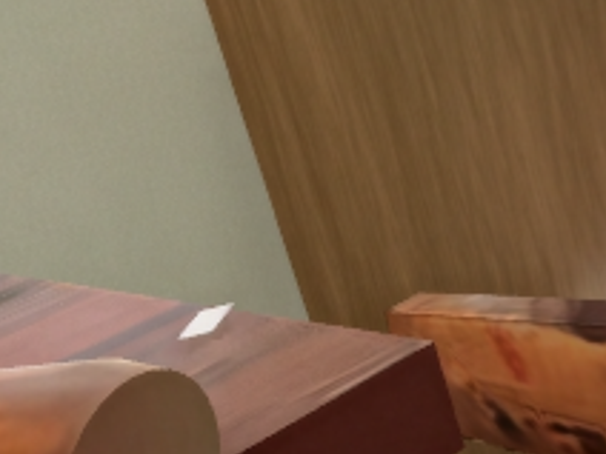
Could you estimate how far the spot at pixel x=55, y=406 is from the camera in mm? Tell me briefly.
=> Around 94 millimeters.
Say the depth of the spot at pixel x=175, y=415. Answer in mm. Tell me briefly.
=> 105 millimeters.
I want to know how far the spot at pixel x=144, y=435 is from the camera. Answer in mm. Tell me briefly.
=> Somewhere near 99 millimeters.
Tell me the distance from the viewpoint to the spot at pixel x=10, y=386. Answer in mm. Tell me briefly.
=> Maybe 101 millimeters.
